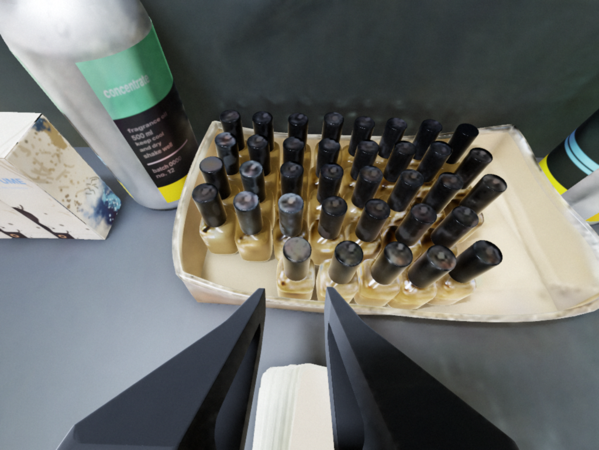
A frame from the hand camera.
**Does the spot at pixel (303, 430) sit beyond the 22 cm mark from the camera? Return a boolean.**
false

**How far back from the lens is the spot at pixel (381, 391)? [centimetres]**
4.9 cm

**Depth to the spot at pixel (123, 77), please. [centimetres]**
14.0 cm

